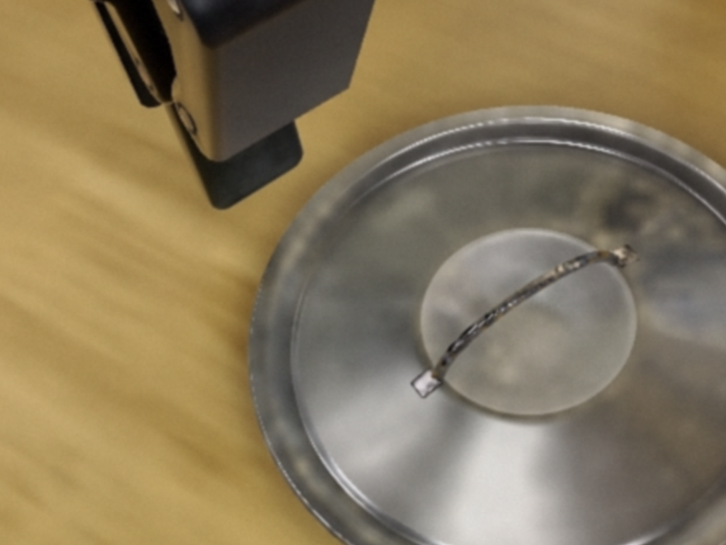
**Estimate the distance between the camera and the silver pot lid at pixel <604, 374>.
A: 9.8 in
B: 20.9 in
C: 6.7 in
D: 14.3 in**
A: 9.8 in

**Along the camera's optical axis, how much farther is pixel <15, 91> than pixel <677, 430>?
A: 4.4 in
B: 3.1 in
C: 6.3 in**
B: 3.1 in

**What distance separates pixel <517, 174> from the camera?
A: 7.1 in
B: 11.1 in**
B: 11.1 in

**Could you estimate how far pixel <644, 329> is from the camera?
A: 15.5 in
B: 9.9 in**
B: 9.9 in

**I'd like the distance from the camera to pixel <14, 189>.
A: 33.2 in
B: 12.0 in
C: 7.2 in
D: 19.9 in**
B: 12.0 in

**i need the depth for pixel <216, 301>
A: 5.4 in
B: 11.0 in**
B: 11.0 in

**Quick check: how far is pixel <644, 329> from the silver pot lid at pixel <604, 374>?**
0.5 in

